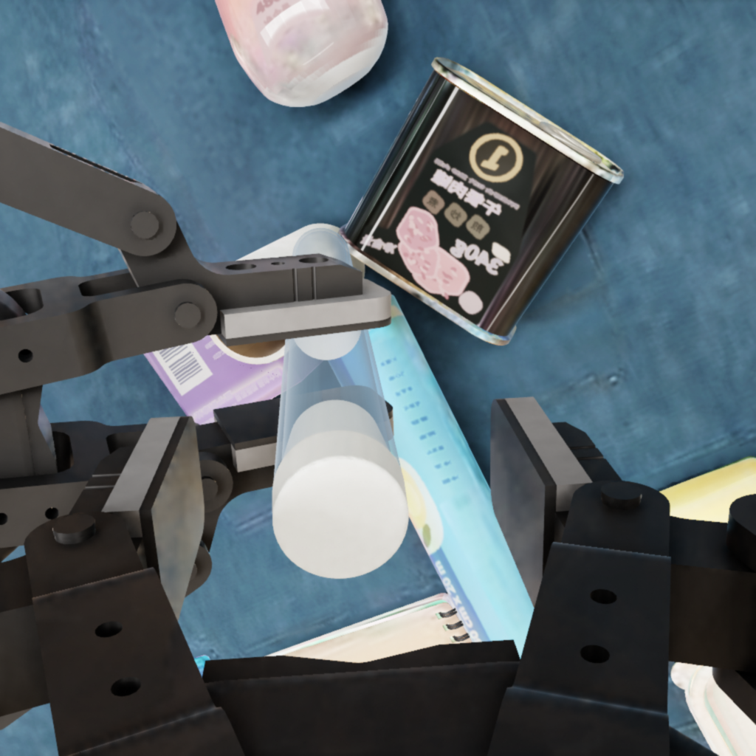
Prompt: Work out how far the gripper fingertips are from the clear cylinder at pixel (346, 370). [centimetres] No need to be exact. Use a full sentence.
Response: The separation between the fingertips and the clear cylinder at pixel (346, 370) measures 2 centimetres.

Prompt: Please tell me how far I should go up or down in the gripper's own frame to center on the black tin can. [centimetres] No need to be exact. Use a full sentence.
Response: In the gripper's own frame, the black tin can's up/down displacement from the approach line is 1 centimetre up.

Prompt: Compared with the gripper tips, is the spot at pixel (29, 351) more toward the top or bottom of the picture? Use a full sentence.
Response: The spot at pixel (29, 351) is closer to the top edge than the gripper tips.

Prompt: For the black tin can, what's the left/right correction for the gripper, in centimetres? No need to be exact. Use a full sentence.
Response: The side-to-side move that centers the gripper on the black tin can is 8 centimetres right.

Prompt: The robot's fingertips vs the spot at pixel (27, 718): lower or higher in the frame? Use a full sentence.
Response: The robot's fingertips are higher in the frame.

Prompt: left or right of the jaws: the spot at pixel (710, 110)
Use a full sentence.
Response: To line up with the spot at pixel (710, 110), the gripper must shift right.

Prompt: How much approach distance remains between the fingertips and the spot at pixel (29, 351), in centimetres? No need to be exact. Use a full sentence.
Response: Along the tool axis, the spot at pixel (29, 351) sits beyond the tool tip by 2 centimetres.

